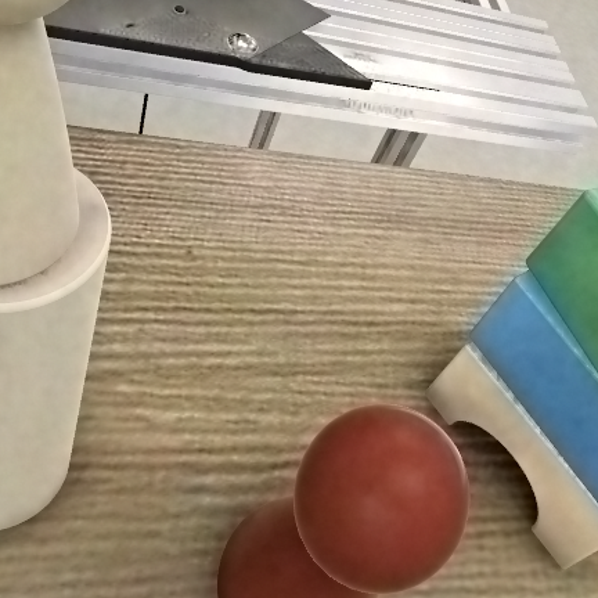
Operator: Which is nearer in depth, the blue rectangular block at (530, 352) or the spot at pixel (456, 399)?
Robot: Looks like the blue rectangular block at (530, 352).
Operator: the cream block at (572, 519) vs the spot at pixel (270, 8), which is further away
Robot: That's the spot at pixel (270, 8).
Operator: Is the spot at pixel (44, 582) more distant from the camera than 10 inches? True or false?
Robot: false
